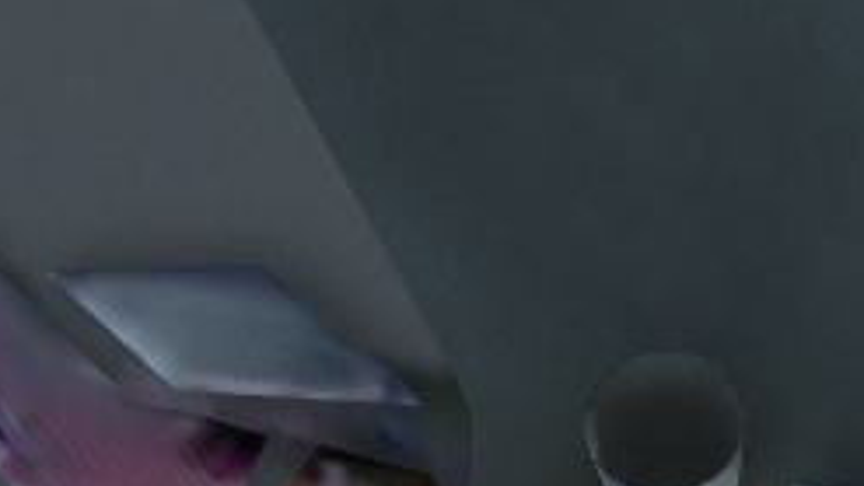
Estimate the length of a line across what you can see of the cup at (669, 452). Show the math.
Actual size ≈ 7.4 cm
Opposite edges: (591, 452), (741, 452)
Size in the image = 741 - 591 = 150 px
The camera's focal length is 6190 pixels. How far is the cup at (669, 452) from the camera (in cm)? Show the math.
Depth = focal length · actual size / size in the image = 6190 · 7.4 / 150 = 305.4 cm
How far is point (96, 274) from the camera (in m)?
2.897
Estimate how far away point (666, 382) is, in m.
2.945
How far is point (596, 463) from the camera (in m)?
2.898
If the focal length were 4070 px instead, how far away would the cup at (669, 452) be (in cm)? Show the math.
Depth = focal length · actual size / size in the image = 4070 · 7.4 / 150 = 200.8 cm
